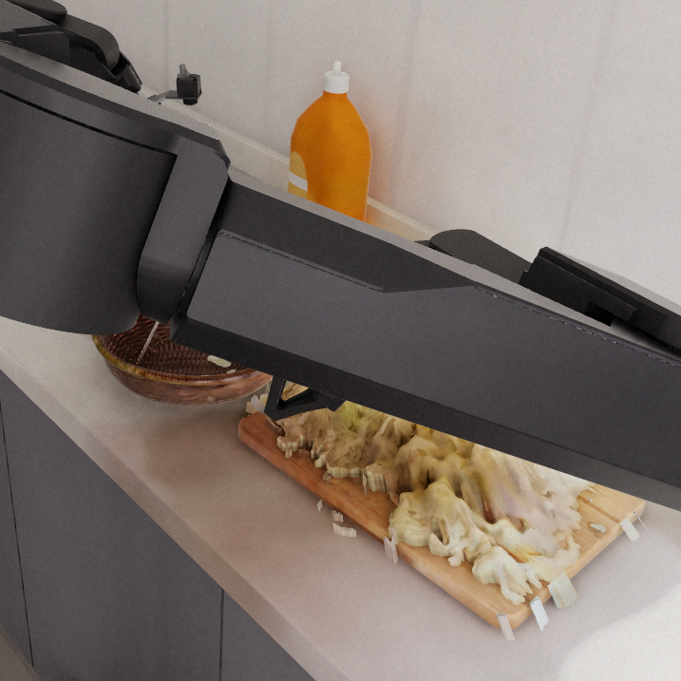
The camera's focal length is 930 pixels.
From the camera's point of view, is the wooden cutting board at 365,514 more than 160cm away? Nope.
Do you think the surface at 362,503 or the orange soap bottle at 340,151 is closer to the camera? The surface at 362,503.
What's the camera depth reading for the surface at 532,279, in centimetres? 62.1cm.
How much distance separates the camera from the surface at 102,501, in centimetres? 109.4cm.
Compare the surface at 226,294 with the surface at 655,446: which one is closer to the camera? The surface at 226,294.
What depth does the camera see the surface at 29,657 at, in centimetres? 153.4cm.
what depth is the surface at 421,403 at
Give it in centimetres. 47.5cm.
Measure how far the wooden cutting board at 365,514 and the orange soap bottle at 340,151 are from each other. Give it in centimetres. 60.9cm.
